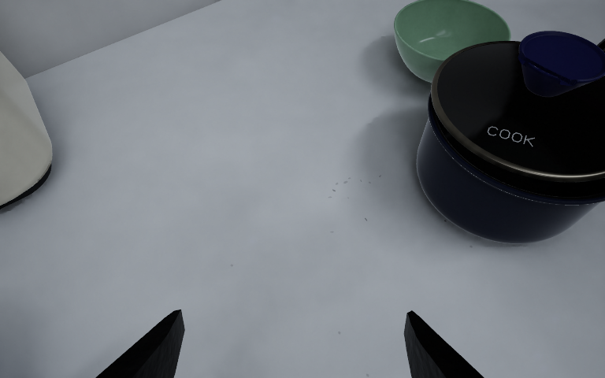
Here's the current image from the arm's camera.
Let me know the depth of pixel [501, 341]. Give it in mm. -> approx. 272 millimeters
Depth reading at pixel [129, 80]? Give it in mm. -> approx. 457 millimeters
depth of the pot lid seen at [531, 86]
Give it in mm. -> approx. 267 millimeters
